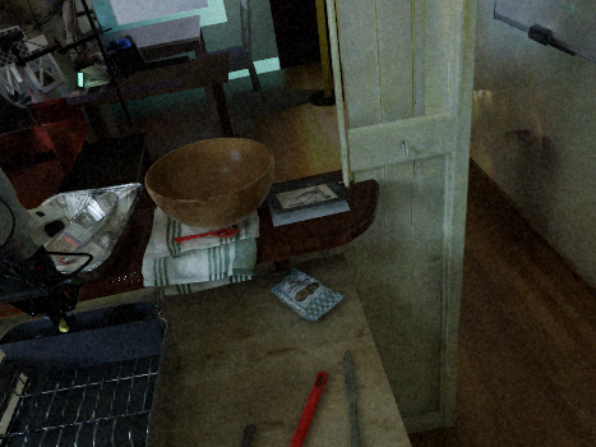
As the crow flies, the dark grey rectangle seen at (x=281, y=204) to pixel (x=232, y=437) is 19.6 inches.
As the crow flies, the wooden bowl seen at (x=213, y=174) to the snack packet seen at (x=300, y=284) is 13.7 inches.
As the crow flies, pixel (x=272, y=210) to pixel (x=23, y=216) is 21.1 inches.
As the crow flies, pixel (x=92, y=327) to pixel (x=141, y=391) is 6.3 inches.
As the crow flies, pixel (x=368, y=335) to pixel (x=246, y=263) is 11.3 inches.
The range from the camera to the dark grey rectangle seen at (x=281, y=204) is 45.2 inches.
